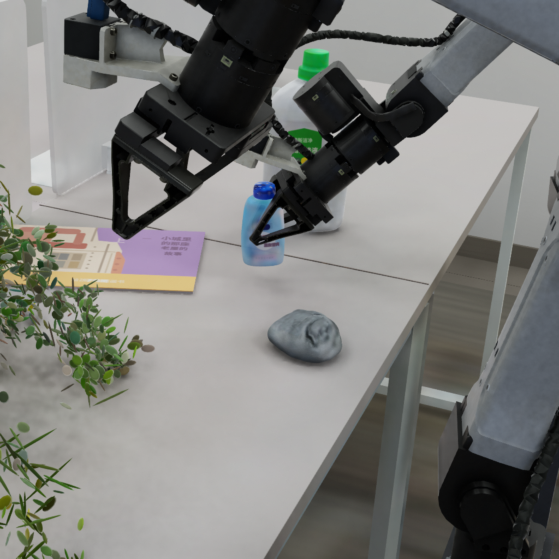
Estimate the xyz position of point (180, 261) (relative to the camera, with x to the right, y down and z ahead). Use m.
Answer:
(-0.130, -0.024, 1.428)

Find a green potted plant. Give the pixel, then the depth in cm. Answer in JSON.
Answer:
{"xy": [9, 312], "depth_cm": 116.6}

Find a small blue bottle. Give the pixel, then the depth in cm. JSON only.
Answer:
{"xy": [250, 215], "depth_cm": 134.9}

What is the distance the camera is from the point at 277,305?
1.338m

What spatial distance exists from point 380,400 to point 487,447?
1.806 meters

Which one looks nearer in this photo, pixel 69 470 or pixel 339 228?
pixel 69 470

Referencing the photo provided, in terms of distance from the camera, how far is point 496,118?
85.32 inches

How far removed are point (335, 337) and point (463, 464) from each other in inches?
17.34

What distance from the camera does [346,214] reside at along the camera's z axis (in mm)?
1633

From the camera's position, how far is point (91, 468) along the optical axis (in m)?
1.004

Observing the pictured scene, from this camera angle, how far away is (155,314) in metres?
1.295

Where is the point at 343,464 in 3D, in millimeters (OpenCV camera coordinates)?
(137, 394, 2323)

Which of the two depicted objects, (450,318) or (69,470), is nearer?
(69,470)

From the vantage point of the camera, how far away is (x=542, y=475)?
76.2cm

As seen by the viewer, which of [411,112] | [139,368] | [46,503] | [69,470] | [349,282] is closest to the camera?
[46,503]

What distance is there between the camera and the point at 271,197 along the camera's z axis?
1.345 metres

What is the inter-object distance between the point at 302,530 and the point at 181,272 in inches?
34.81

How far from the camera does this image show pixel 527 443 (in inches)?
30.38

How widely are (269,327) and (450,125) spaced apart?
95.7 centimetres
